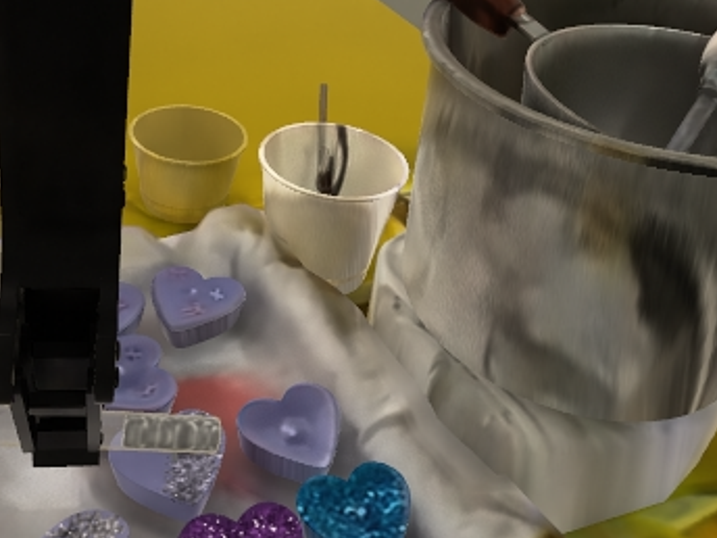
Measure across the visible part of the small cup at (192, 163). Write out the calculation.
True span ≈ 4.7 cm
Edges: (136, 163), (237, 163)
Span in pixels = 237 − 136 = 101 px
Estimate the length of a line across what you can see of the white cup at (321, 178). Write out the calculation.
True span ≈ 6.7 cm
Edges: (274, 131), (380, 237)
Span in pixels = √((380 − 274)² + (237 − 131)²) = 150 px
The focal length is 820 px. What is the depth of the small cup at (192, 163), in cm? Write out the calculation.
Depth = focal length × true span / span in pixels = 820 × 4.7 / 101 = 38.2 cm
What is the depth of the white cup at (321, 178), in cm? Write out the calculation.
Depth = focal length × true span / span in pixels = 820 × 6.7 / 150 = 36.6 cm
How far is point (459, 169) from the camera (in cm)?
24.3
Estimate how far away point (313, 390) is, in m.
0.295
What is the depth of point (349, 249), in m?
0.351
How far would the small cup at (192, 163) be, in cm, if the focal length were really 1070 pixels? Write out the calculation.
Depth = focal length × true span / span in pixels = 1070 × 4.7 / 101 = 49.8 cm
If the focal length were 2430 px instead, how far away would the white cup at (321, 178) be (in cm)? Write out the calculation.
Depth = focal length × true span / span in pixels = 2430 × 6.7 / 150 = 108.5 cm
